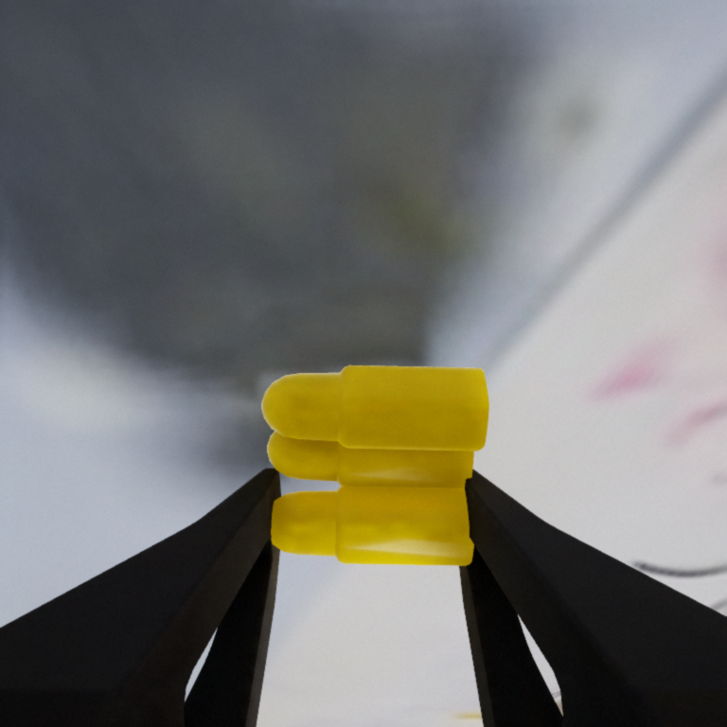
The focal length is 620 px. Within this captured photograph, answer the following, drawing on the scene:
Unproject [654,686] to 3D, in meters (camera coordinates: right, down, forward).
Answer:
(0.024, 0.027, 0.052)

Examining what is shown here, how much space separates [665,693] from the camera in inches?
2.01

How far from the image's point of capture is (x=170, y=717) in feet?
0.21

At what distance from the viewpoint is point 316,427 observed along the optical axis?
0.11 meters

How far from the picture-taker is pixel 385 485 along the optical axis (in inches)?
4.60

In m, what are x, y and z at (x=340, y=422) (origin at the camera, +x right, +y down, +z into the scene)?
(-0.004, 0.010, 0.105)

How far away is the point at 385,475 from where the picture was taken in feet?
0.38

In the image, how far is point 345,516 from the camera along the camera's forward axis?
0.11 metres

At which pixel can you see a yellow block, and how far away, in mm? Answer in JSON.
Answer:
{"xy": [398, 444], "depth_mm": 106}

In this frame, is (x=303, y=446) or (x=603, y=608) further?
(x=303, y=446)

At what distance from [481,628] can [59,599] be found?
69 mm

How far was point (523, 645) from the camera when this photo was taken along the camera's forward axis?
105 mm

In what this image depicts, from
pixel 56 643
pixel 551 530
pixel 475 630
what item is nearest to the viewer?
pixel 56 643

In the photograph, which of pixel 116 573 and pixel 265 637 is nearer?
pixel 116 573

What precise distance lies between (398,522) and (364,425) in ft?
0.07

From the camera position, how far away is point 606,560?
0.08 meters

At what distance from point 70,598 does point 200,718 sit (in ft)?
0.14

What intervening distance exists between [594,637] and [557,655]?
1.1cm
